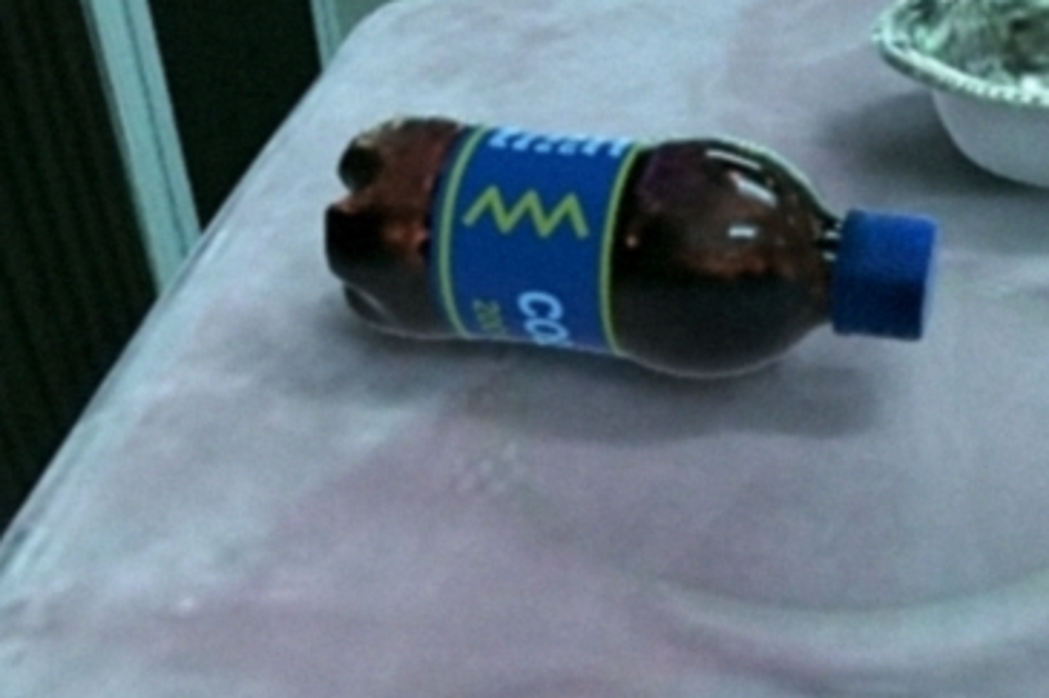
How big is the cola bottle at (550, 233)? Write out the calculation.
Physical size ≈ 12.1 cm
Edge pixels: (333, 203), (833, 273)
Size in the image = √((833 - 333)² + (273 - 203)²) = 505 px
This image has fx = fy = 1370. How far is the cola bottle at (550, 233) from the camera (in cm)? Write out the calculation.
Depth = focal length · physical size / size in the image = 1370 · 12.1 / 505 = 32.8 cm
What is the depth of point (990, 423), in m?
0.32
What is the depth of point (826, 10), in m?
0.57
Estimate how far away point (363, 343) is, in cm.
36.6
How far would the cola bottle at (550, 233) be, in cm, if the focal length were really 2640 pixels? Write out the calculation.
Depth = focal length · physical size / size in the image = 2640 · 12.1 / 505 = 63.3 cm
